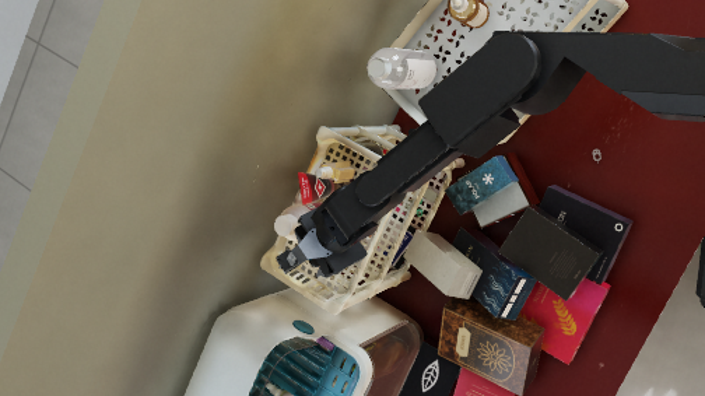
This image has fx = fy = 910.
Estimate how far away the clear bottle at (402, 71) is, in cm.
140.0
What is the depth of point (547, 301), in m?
1.654
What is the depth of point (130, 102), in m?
1.095
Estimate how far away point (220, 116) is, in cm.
128.3
